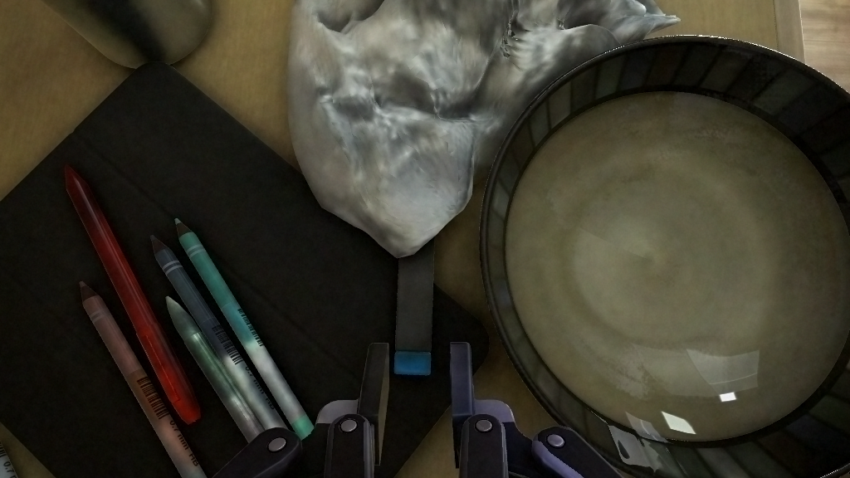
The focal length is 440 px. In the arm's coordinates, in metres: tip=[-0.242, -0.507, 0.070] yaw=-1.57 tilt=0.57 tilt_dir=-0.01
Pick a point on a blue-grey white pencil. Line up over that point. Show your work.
Blue-grey white pencil: at (216, 334)
Where the gripper would land: (420, 353)
Gap right in the image ≈ -0.102 m
Gap up in the image ≈ 0.009 m
Image right, in the arm's axes = (cos(yaw), sin(yaw)) = (cos(-1.57), sin(-1.57)) = (0.001, -1.000)
Image up, in the arm's axes = (-sin(yaw), cos(yaw)) = (1.000, 0.001)
Move = gap right × image right + gap up × image up = -0.102 × (0.001, -1.000) + 0.009 × (1.000, 0.001) = (0.009, 0.102) m
Target = tip + move = (-0.242, -0.507) + (0.009, 0.102) = (-0.233, -0.405) m
Length of the move = √(0.009² + 0.102²) = 0.102 m
Already lined up (within 0.02 m)? 0.102 ≥ 0.02, so no
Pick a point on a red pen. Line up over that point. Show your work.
Red pen: at (174, 382)
Where the gripper would land: (420, 353)
Gap right in the image ≈ -0.119 m
Gap up in the image ≈ -0.013 m
Image right, in the arm's axes = (cos(yaw), sin(yaw)) = (cos(-1.57), sin(-1.57)) = (0.001, -1.000)
Image up, in the arm's axes = (-sin(yaw), cos(yaw)) = (1.000, 0.001)
Move = gap right × image right + gap up × image up = -0.119 × (0.001, -1.000) + (-0.013) × (1.000, 0.001) = (-0.013, 0.119) m
Target = tip + move = (-0.242, -0.507) + (-0.013, 0.119) = (-0.255, -0.388) m
Length of the move = √((-0.013)² + 0.119²) = 0.120 m
Already lined up (within 0.02 m)? 0.120 ≥ 0.02, so no
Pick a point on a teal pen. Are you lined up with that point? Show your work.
Teal pen: at (297, 415)
Where the gripper would land: (420, 353)
Gap right in the image ≈ -0.059 m
Gap up in the image ≈ -0.029 m
Image right, in the arm's axes = (cos(yaw), sin(yaw)) = (cos(-1.57), sin(-1.57)) = (0.001, -1.000)
Image up, in the arm's axes = (-sin(yaw), cos(yaw)) = (1.000, 0.001)
Move = gap right × image right + gap up × image up = -0.059 × (0.001, -1.000) + (-0.029) × (1.000, 0.001) = (-0.029, 0.059) m
Target = tip + move = (-0.242, -0.507) + (-0.029, 0.059) = (-0.271, -0.448) m
Length of the move = √((-0.029)² + 0.059²) = 0.066 m
Lined up (within 0.02 m)? 0.066 ≥ 0.02, so no
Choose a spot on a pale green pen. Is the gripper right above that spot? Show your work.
Pale green pen: at (223, 381)
Where the gripper would land: (420, 353)
Gap right in the image ≈ -0.096 m
Gap up in the image ≈ -0.013 m
Image right, in the arm's axes = (cos(yaw), sin(yaw)) = (cos(-1.57), sin(-1.57)) = (0.001, -1.000)
Image up, in the arm's axes = (-sin(yaw), cos(yaw)) = (1.000, 0.001)
Move = gap right × image right + gap up × image up = -0.096 × (0.001, -1.000) + (-0.013) × (1.000, 0.001) = (-0.013, 0.096) m
Target = tip + move = (-0.242, -0.507) + (-0.013, 0.096) = (-0.255, -0.411) m
Length of the move = √((-0.013)² + 0.096²) = 0.097 m
Lined up (within 0.02 m)? 0.097 ≥ 0.02, so no
